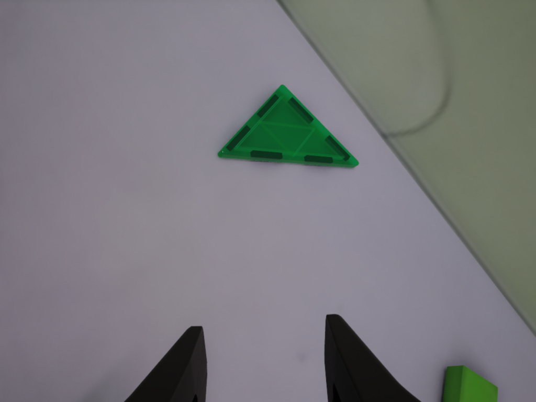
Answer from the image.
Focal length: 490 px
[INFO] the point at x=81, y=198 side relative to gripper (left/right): left
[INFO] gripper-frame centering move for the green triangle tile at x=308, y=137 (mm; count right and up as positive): (26, -27)
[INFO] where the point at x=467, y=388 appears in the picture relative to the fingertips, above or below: below
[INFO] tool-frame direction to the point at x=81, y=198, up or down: down
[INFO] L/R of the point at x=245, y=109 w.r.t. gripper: left
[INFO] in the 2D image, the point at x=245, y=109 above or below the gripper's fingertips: above
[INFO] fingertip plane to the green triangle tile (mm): 200
